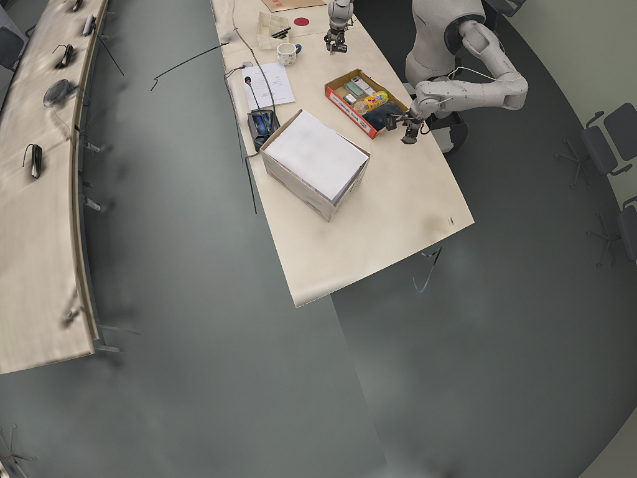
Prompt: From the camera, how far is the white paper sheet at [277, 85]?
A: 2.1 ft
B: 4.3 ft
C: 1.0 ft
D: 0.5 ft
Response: B: 4.3 ft

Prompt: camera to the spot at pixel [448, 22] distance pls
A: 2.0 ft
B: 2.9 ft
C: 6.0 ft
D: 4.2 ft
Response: B: 2.9 ft

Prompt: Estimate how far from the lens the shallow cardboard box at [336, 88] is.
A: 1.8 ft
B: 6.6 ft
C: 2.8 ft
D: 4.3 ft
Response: D: 4.3 ft

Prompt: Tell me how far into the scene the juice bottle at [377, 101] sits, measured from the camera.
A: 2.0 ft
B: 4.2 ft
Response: B: 4.2 ft

